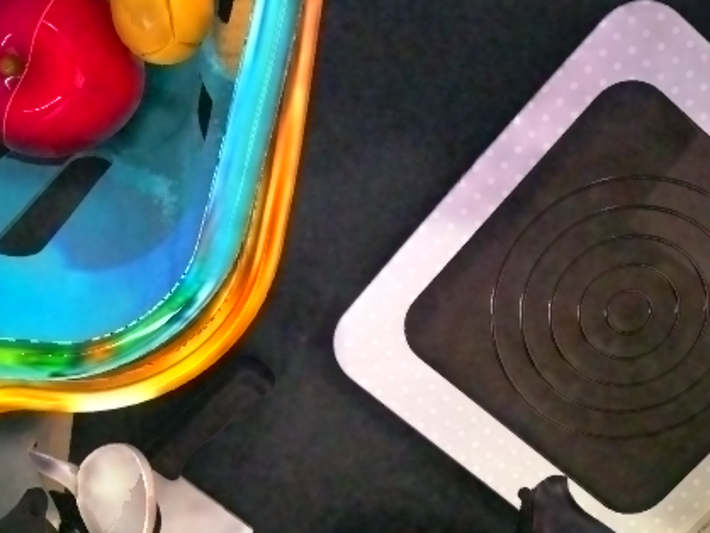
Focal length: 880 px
Along the viewing direction, how far away is the toy spoon at (114, 494)? In centimeters, please. A rough figure will do.
Approximately 26 centimetres.
Along the viewing direction, how far away is the spot at pixel (522, 330)? In centimeters, please. A rough figure will do.
Approximately 29 centimetres.
Along the viewing direction, how far away is the spot at pixel (486, 489)? In centimeters, please. A rough figure will do.
Approximately 34 centimetres.
Along the viewing direction, how far away is the spot at pixel (564, 287)? In centimeters, please. A rough figure will do.
Approximately 29 centimetres.
